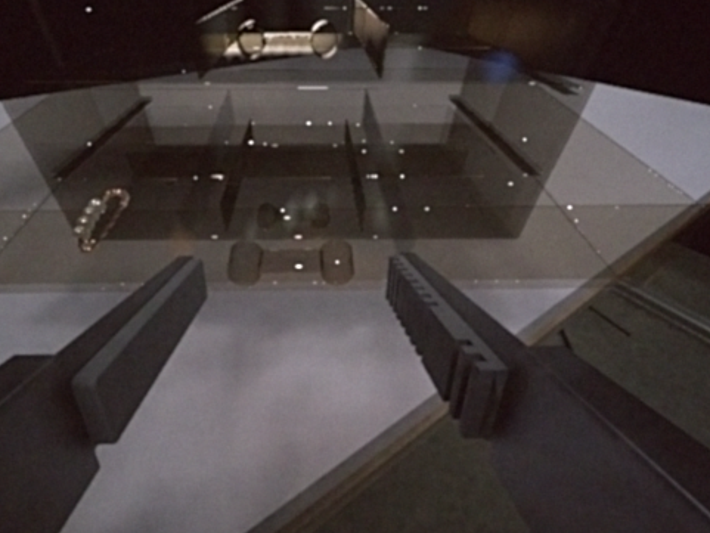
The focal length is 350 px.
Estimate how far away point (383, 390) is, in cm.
12.3
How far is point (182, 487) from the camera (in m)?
0.101
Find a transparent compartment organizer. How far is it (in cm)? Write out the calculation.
Location: (461, 158)
Endpoints: (35, 150), (554, 146)
Apparent size = √((554 - 35)² + (150 - 146)²) = 519 px
Actual size ≈ 21.3 cm
Depth = focal length × actual size / apparent size = 350 × 21.3 / 519 = 14.4 cm
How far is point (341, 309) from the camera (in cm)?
15.1
